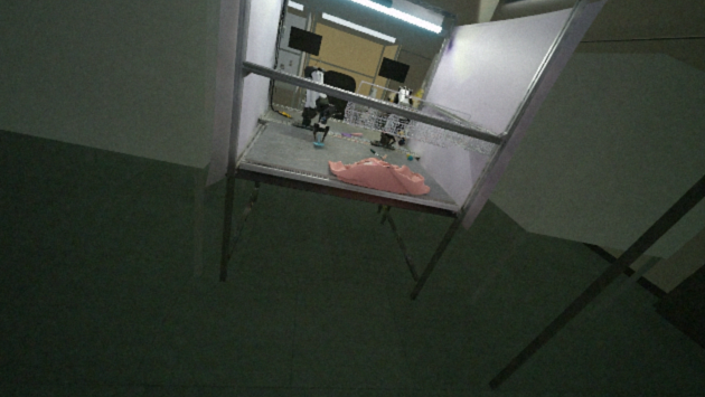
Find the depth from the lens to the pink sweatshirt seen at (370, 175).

117.6 cm

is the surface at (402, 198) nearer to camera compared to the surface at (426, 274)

Yes

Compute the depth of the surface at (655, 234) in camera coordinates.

87.7 cm

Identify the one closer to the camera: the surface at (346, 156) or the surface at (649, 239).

The surface at (649, 239)

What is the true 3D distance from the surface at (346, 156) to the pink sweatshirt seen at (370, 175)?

39.6 cm

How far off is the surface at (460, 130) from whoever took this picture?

112.5 cm

